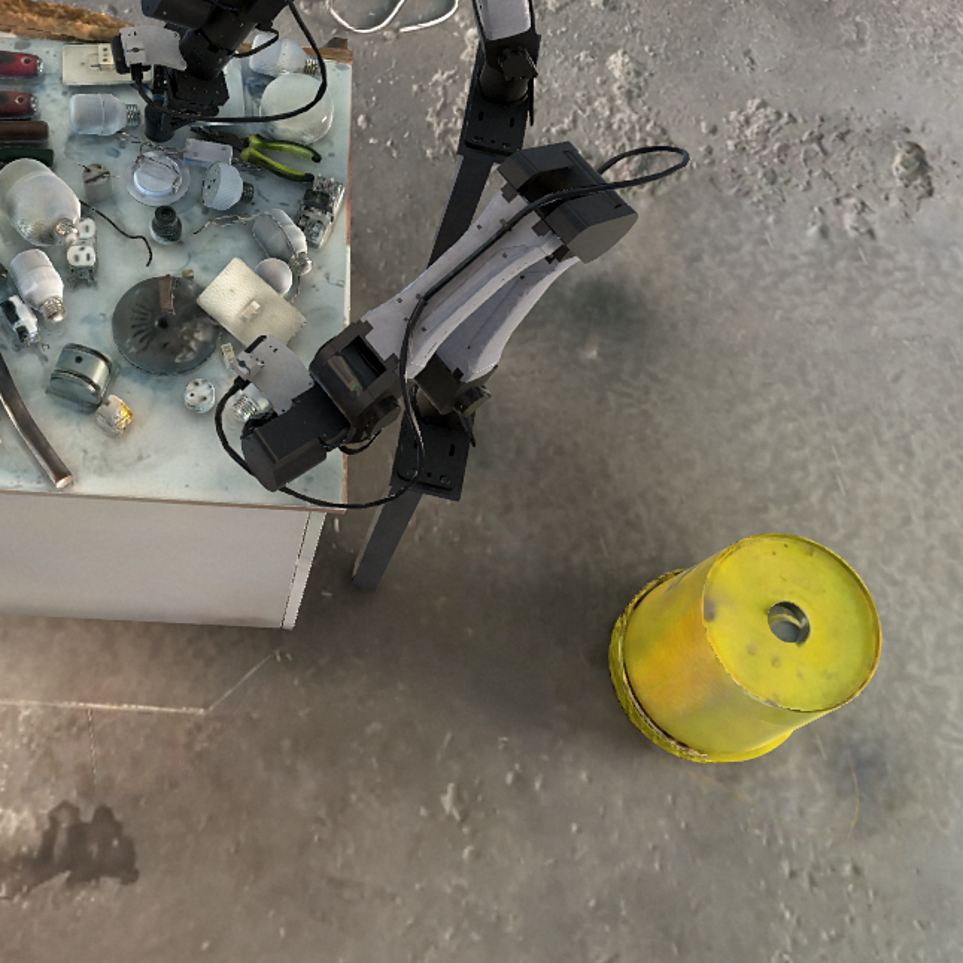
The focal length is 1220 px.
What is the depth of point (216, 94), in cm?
142.0
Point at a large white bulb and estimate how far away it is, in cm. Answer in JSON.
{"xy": [30, 200], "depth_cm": 137.3}
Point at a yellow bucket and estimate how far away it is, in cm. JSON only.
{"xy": [740, 610], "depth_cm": 172.2}
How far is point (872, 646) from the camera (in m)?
1.714
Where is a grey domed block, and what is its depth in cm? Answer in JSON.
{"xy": [91, 370], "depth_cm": 134.4}
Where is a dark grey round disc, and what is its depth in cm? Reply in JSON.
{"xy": [155, 345], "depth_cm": 139.5}
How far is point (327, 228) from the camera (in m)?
1.480
